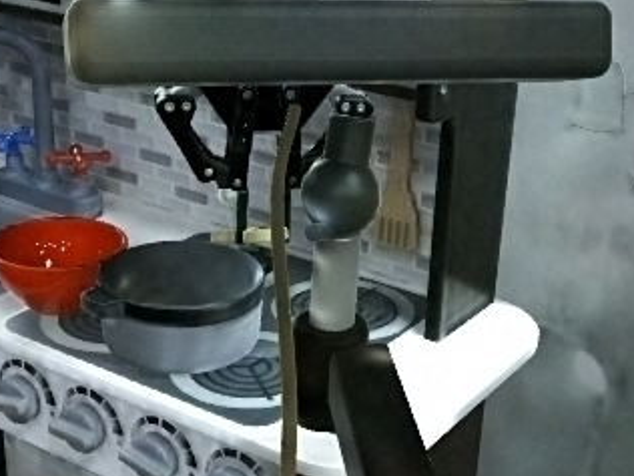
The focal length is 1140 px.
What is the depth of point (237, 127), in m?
0.686
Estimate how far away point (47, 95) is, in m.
1.073
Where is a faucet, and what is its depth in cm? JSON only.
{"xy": [25, 41], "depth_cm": 104.9}
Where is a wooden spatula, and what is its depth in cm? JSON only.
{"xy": [406, 229], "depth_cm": 96.3}
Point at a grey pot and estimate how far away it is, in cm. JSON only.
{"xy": [159, 326], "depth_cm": 79.4}
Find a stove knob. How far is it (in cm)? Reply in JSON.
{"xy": [83, 432], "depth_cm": 84.4}
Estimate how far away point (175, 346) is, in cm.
80.2
